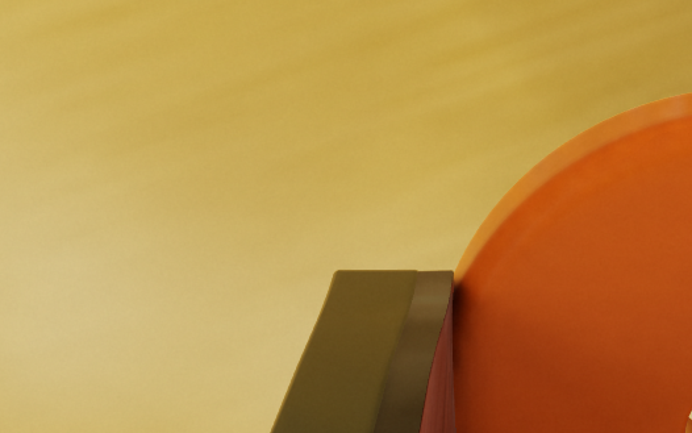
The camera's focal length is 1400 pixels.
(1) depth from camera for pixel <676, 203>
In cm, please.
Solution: 7.6 centimetres from the camera.
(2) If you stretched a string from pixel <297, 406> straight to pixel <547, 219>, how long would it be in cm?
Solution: Best guess: 2.1 centimetres.
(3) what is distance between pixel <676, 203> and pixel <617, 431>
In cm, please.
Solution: roughly 1.4 centimetres
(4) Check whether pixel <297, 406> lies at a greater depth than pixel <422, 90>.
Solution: no
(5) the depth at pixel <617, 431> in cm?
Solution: Its depth is about 8.0 centimetres.
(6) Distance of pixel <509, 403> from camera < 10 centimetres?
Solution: yes
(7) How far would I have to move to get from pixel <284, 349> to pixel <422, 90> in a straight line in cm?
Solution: About 3.8 centimetres, straight-line.
